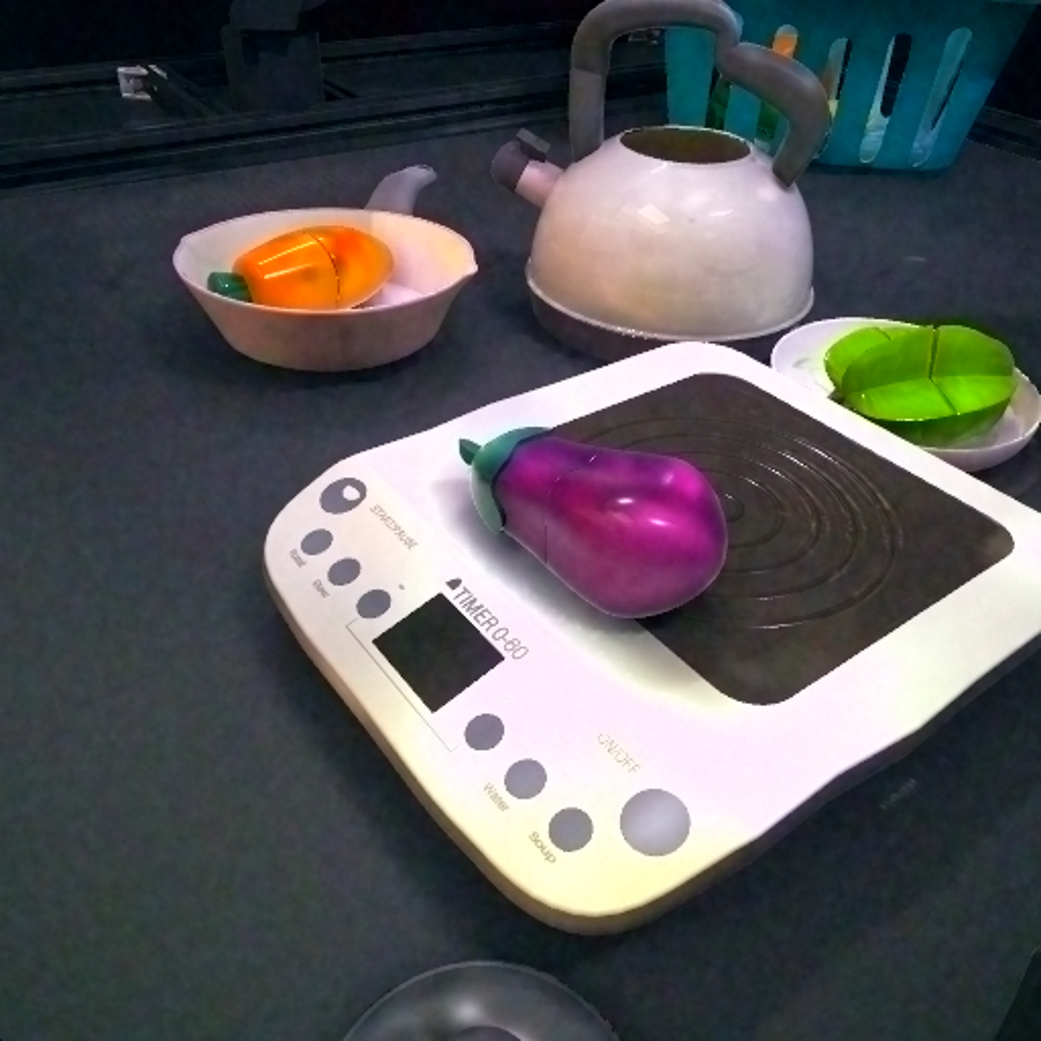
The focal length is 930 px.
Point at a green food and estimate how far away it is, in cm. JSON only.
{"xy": [972, 397], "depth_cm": 32.1}
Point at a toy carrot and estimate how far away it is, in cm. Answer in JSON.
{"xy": [369, 271], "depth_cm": 39.4}
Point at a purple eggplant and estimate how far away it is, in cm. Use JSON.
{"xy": [617, 525], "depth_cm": 20.0}
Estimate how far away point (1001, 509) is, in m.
0.259
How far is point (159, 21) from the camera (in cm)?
73.5
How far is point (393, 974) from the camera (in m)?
0.184
